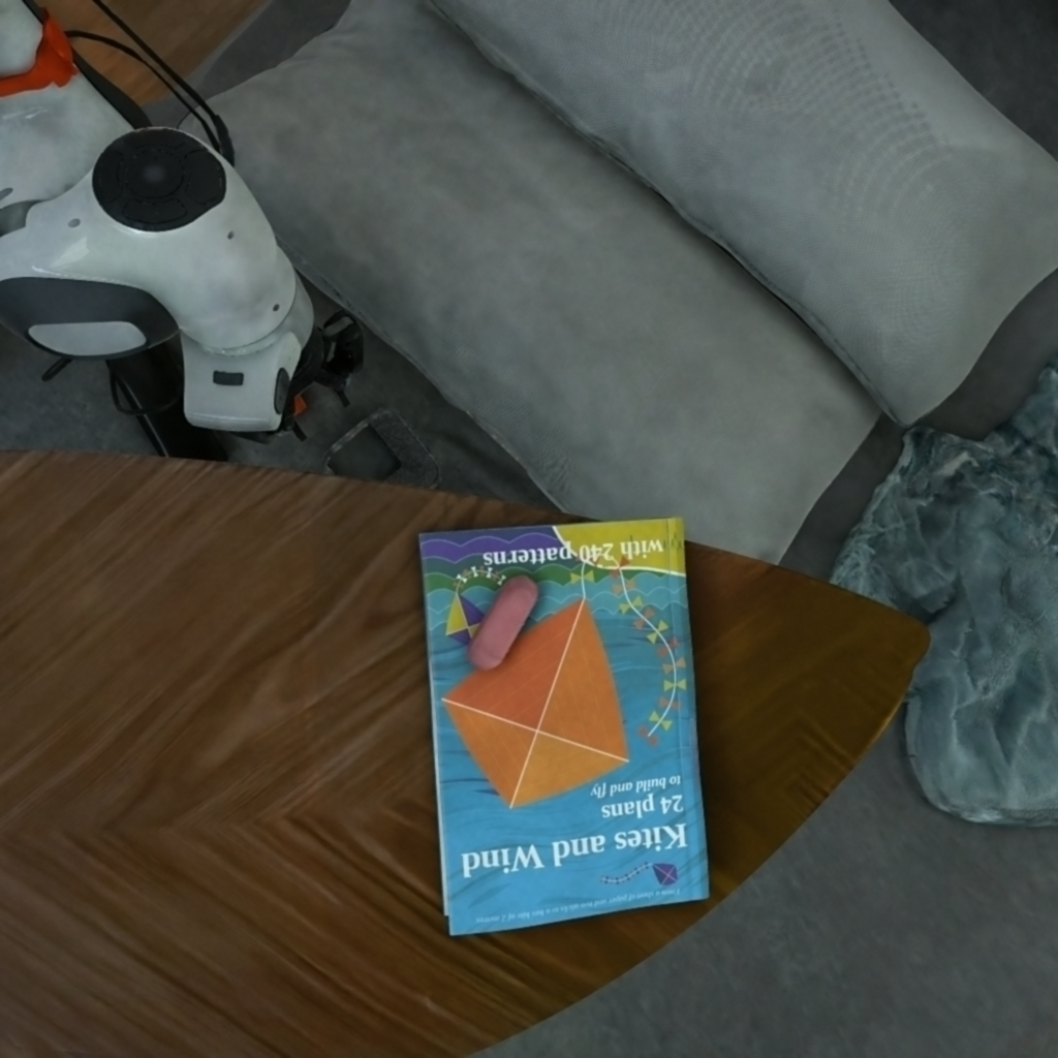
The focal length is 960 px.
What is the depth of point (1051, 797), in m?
1.128
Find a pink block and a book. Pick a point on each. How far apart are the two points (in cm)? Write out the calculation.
Pink block: at (522, 600), depth ≈ 55.2 cm
Book: at (529, 750), depth ≈ 56.3 cm
Gap across the image ≈ 8.9 cm
Depth gap = 56.3 - 55.2 = 1.1 cm
Distance = √(gap across the image² + depth gap²) = √(8.9² + 1.1²) = 9.0 cm
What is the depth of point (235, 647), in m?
0.559
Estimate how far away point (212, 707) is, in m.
0.556
